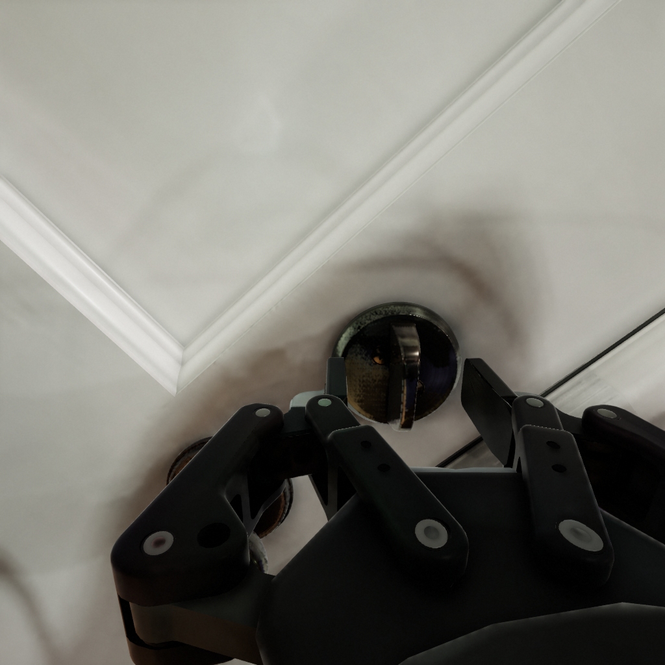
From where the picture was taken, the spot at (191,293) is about 20 centimetres away.
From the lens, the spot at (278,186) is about 18 centimetres away.
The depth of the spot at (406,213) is 17 centimetres.
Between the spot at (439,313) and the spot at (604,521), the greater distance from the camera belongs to the spot at (439,313).
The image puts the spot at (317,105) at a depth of 17 centimetres.
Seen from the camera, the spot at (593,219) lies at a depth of 17 centimetres.
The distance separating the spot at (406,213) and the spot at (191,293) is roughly 11 centimetres.
